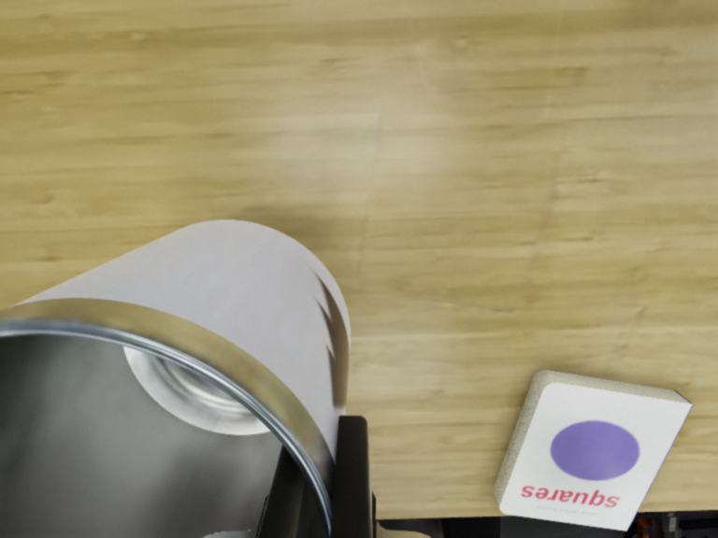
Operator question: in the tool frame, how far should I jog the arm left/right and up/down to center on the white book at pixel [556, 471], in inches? right: 5.0 in, then down: 4.7 in
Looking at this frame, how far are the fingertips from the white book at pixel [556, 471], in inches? 8.1 in
